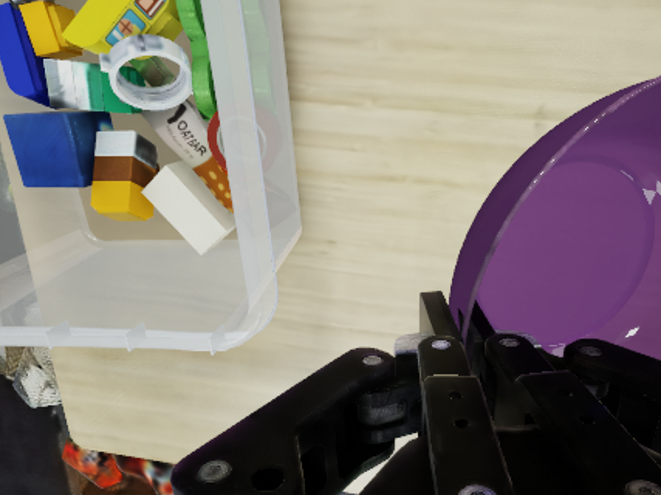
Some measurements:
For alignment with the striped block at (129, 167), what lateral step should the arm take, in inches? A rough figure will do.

Left 8 inches.

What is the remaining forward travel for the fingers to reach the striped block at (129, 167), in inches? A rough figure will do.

9 inches.

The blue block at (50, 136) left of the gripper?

Yes.

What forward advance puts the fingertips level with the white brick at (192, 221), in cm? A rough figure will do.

23 centimetres.

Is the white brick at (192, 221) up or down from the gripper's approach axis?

Down.

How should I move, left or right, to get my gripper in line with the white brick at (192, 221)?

Left.

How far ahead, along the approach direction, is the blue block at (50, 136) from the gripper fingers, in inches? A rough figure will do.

9 inches.

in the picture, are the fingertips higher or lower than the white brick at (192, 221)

Lower.

